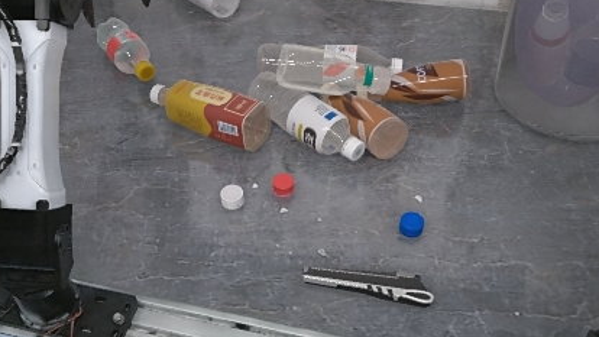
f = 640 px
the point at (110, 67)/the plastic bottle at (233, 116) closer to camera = The plastic bottle at (233, 116).
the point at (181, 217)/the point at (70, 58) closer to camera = The point at (181, 217).
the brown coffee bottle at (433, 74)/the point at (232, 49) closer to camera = The brown coffee bottle at (433, 74).
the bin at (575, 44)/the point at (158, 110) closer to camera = The bin at (575, 44).
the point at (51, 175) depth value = 659 millimeters.
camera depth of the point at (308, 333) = 721 millimeters.
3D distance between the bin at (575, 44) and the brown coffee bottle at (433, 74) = 193 millimeters.
